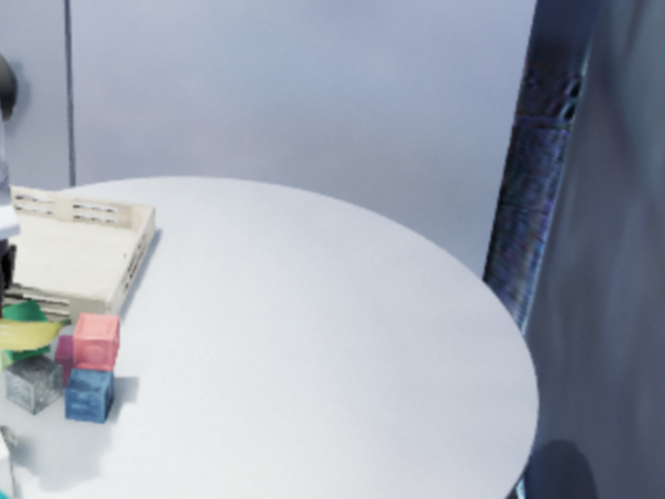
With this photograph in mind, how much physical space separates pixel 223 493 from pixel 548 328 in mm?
1226

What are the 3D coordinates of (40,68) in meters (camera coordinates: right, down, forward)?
(-0.644, -0.401, 2.543)

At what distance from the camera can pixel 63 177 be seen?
2688mm

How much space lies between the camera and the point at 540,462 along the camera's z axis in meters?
2.414

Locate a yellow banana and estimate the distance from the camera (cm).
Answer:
(24, 334), 141.4 cm

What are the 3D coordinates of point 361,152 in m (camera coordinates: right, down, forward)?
(0.066, -0.219, 2.590)

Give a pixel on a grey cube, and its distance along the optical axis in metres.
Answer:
(22, 384), 1.524 metres

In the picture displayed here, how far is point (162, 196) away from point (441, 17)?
29.55 inches

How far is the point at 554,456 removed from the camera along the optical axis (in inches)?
89.48

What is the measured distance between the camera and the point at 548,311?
2.528m

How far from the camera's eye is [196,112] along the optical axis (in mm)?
2570

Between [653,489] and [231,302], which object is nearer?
[653,489]

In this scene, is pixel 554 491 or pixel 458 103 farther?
pixel 458 103

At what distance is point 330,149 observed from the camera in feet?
8.510

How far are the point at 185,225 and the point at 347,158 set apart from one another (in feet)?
2.340

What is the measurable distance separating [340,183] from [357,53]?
1.052 ft

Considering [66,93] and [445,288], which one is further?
[66,93]

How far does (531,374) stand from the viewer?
1.715m

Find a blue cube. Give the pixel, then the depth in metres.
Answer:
[97,401], 1.517 metres

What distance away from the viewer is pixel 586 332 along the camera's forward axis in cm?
212.7
